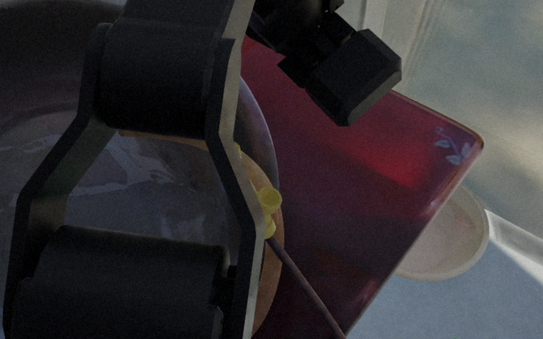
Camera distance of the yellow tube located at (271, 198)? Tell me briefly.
Depth: 53.3 cm.
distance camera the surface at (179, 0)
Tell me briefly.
About 27.7 cm from the camera.
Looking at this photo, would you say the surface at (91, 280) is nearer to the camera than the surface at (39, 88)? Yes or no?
Yes
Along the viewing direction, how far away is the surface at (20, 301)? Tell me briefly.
Roughly 24.8 cm.
